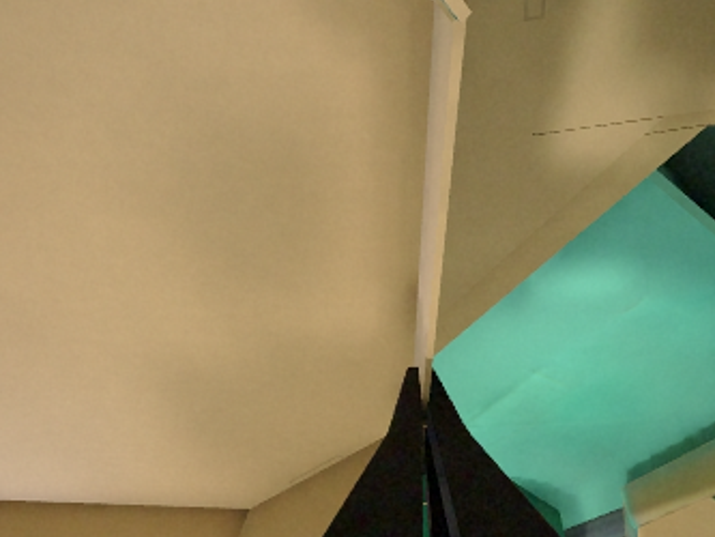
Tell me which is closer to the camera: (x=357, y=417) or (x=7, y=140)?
(x=7, y=140)

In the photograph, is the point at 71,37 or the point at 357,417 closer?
the point at 71,37

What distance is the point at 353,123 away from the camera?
10.9 cm

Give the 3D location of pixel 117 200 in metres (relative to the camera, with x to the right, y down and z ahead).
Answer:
(-0.063, -0.017, 0.128)

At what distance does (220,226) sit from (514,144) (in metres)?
0.131

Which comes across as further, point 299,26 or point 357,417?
point 357,417

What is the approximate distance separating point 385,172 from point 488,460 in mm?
71

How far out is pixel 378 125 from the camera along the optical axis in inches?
4.28

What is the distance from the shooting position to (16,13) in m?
0.104

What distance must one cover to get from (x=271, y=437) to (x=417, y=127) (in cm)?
14.1

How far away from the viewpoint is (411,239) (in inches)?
4.93

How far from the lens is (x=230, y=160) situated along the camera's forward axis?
11.8 cm

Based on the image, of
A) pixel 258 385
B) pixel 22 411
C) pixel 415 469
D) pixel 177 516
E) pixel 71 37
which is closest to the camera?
pixel 415 469

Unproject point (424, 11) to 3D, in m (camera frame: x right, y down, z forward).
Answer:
(0.014, -0.050, 0.095)

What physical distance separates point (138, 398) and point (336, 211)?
0.119 metres

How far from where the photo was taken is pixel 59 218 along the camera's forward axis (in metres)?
0.133

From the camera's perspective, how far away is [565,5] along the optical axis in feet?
0.541

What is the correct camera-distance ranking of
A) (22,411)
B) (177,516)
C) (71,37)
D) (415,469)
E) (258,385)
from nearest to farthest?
(415,469), (71,37), (258,385), (22,411), (177,516)

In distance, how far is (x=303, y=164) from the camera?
0.116 metres

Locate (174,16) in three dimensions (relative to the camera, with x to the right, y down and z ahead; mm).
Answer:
(-36, -50, 101)

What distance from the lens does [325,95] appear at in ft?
0.349

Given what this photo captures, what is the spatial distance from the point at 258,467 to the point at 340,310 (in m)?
0.108

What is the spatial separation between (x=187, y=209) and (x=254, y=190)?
20 mm
